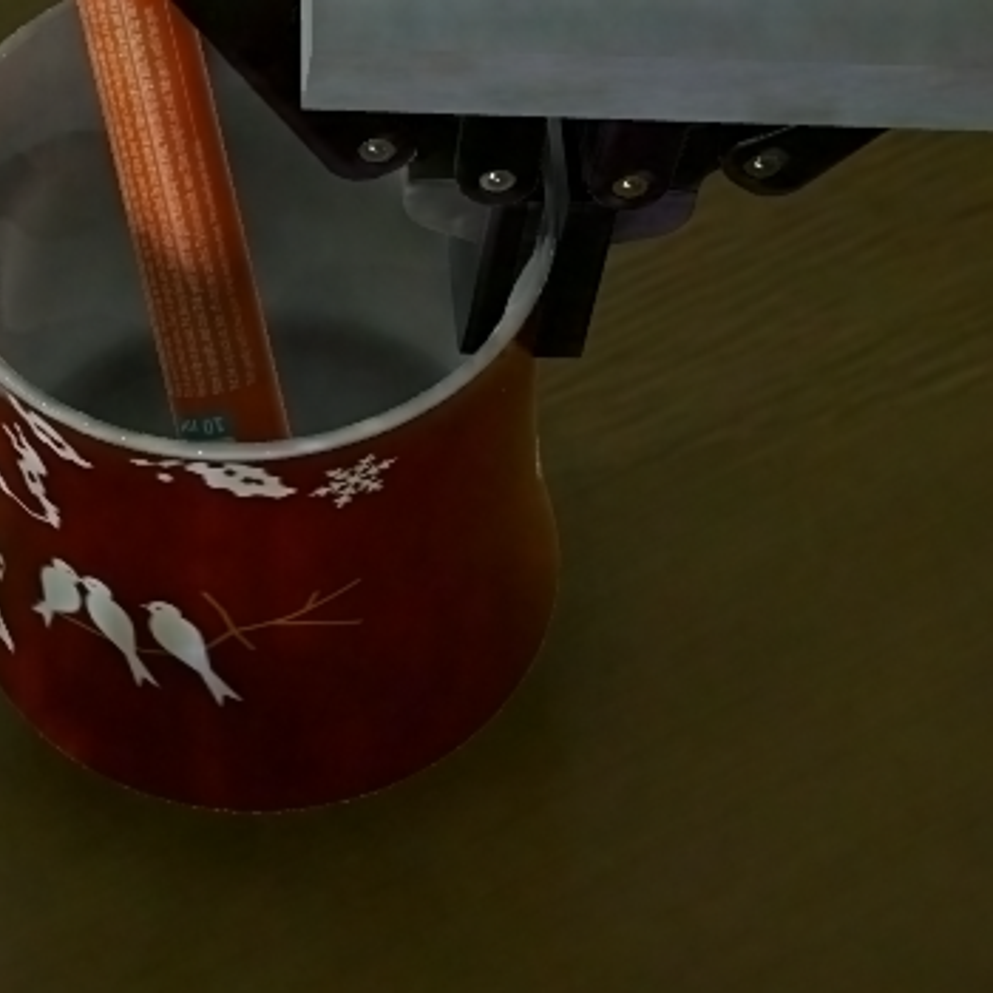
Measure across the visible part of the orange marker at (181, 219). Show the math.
Physical size ≈ 1.6 cm
Endpoints: (130, 232), (237, 207)
Size in pixels = √((237 − 130)² + (232 − 207)²) = 110 px
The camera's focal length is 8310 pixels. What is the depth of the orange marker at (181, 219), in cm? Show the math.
Depth = focal length × physical size ÷ size in pixels = 8310 × 1.6 ÷ 110 = 120.9 cm
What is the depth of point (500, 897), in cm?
127.4
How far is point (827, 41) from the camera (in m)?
1.025
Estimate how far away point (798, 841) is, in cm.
127.7
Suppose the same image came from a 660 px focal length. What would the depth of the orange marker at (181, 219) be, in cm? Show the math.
Depth = focal length × physical size ÷ size in pixels = 660 × 1.6 ÷ 110 = 9.6 cm
